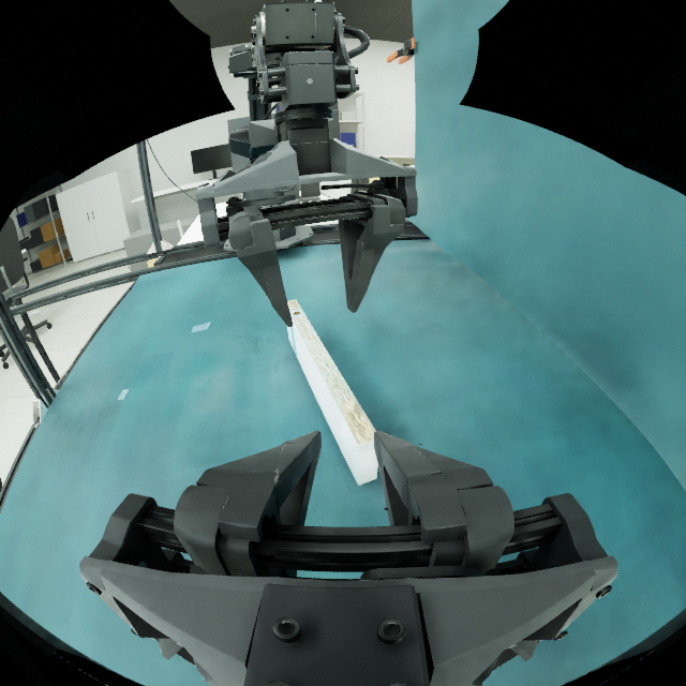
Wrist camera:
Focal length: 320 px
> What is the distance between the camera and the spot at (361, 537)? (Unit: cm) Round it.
Approx. 8 centimeters.
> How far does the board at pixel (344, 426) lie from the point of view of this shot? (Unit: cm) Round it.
Approx. 22 centimeters.
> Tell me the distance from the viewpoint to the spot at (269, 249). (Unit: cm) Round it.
Approx. 18 centimeters.
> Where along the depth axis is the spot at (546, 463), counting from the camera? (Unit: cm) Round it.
Approx. 23 centimeters.
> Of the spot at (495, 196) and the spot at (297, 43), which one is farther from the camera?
The spot at (495, 196).
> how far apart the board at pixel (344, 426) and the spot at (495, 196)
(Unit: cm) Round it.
Approx. 49 centimeters.
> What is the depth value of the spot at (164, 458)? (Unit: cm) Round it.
Approx. 25 centimeters.
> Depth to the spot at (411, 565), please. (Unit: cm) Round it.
Approx. 7 centimeters.
